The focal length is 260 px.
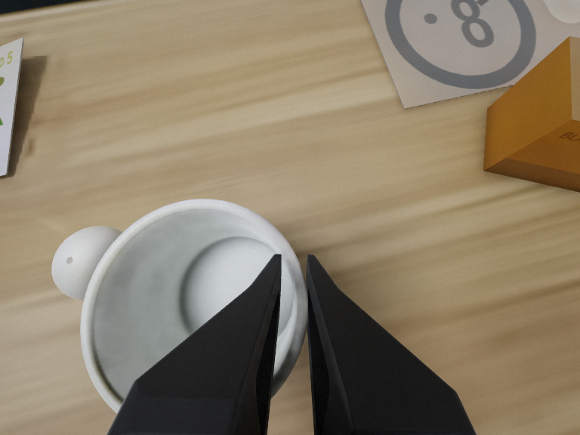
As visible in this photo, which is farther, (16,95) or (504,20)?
(504,20)

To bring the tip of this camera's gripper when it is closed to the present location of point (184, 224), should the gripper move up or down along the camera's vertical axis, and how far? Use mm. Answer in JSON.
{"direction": "up", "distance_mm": 18}

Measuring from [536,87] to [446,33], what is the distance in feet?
0.408

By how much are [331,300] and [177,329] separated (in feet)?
0.441

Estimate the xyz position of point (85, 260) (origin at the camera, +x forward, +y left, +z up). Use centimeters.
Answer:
(11.4, 8.9, -1.9)

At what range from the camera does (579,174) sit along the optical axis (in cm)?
21.3

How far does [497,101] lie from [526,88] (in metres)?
0.033

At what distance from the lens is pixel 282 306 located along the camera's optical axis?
0.608 feet

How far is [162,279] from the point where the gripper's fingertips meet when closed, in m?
0.089

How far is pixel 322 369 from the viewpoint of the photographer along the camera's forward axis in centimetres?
9.1

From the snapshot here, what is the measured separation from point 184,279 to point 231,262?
3.5 cm

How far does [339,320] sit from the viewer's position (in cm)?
6.4

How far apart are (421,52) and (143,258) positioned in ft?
1.037

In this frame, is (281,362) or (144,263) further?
(144,263)

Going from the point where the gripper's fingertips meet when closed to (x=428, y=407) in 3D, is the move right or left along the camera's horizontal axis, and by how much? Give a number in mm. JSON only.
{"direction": "right", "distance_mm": 20}

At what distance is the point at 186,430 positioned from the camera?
1.51 inches

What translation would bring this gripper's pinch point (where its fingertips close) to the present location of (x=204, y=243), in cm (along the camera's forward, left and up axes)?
(5.9, 6.0, 0.4)

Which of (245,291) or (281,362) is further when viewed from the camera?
(281,362)

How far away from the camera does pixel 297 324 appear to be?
102mm

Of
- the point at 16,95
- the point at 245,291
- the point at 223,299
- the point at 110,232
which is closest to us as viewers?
the point at 245,291

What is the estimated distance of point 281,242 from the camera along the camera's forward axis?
0.356ft

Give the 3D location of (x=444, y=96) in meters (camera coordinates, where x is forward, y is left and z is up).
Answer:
(0.258, -0.152, 0.120)

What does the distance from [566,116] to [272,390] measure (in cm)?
23.8

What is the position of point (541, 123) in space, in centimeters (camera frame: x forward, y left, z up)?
(18.8, -18.1, 6.8)

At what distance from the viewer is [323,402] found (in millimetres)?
85

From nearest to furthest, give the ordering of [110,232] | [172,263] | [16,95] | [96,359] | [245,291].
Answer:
1. [245,291]
2. [96,359]
3. [110,232]
4. [172,263]
5. [16,95]

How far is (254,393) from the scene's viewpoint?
5.8cm
